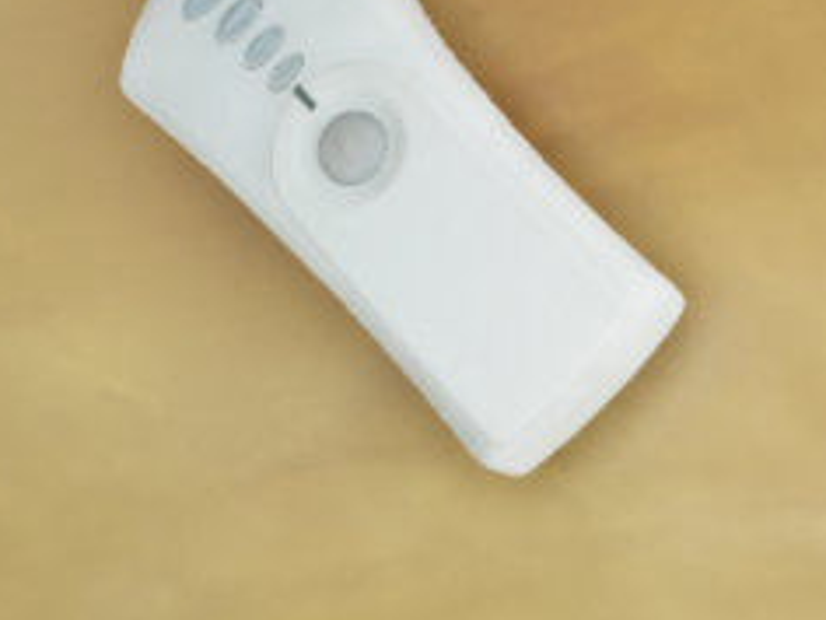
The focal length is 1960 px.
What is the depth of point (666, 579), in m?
0.370
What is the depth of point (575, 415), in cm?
36.8
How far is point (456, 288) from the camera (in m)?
0.365
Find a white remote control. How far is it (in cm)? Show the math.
Pixel: (397, 124)
Edge pixels: (304, 263), (482, 91)
Span in pixels = sqrt((482 - 304)**2 + (263 - 91)**2) = 248 px
Actual span ~ 4.8 cm
Distance from the camera = focal length * actual span / span in pixels = 1960 * 4.8 / 248 = 37.9 cm
